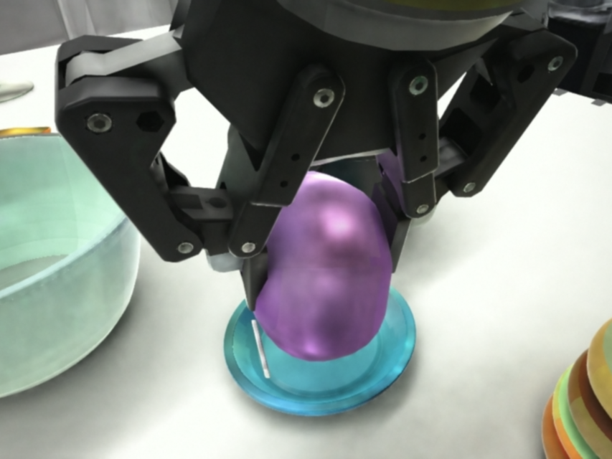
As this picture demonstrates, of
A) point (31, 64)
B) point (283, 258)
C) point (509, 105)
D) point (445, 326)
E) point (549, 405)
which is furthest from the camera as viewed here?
point (31, 64)

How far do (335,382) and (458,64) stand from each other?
157mm

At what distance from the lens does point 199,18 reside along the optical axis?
0.095 m

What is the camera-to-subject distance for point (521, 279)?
27.4 cm

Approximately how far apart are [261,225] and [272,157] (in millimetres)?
29

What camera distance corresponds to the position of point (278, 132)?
0.114m

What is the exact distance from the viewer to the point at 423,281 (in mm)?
279

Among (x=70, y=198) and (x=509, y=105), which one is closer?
(x=509, y=105)

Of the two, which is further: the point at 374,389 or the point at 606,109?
the point at 606,109

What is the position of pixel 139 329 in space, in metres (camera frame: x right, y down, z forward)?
(-0.093, 0.056, 0.263)

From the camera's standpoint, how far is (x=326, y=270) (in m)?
0.155

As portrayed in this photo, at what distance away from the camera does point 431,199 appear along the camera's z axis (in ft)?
0.522

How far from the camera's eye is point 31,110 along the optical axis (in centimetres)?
54.5

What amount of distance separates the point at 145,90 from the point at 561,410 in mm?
184

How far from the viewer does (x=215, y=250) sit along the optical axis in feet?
0.490

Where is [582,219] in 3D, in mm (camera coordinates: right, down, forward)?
(196, -7, 318)

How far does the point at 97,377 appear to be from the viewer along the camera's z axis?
0.238 meters

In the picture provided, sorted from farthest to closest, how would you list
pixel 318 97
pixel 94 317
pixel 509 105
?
pixel 94 317 > pixel 509 105 > pixel 318 97

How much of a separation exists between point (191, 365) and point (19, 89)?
1.712 ft

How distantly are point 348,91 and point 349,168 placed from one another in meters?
0.133

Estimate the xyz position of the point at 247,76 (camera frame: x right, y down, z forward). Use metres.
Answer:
(-0.013, -0.035, 0.105)

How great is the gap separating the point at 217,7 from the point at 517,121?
10.0 cm

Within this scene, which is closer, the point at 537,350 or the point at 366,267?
the point at 366,267
